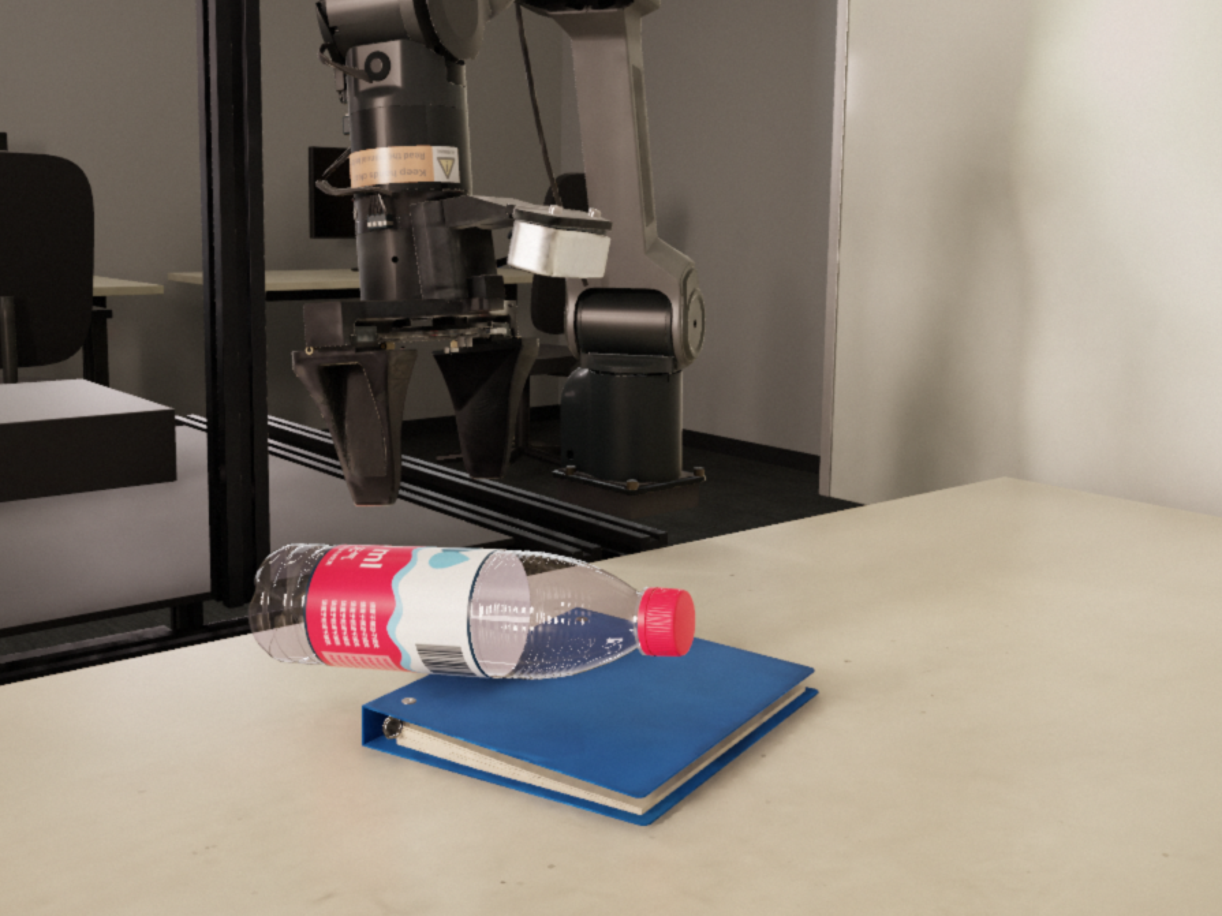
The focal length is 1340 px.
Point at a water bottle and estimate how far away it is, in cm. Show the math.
Location: (549, 630)
Edges: (446, 674), (451, 547)
Size in the image = sqrt((451 - 446)^2 + (674 - 547)^2) = 127 px
Physical size ≈ 6.1 cm
Distance = focal length * physical size / size in the image = 1340 * 6.1 / 127 = 64.4 cm
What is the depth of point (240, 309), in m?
0.867
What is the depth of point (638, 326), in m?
0.988
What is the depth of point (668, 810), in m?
0.569
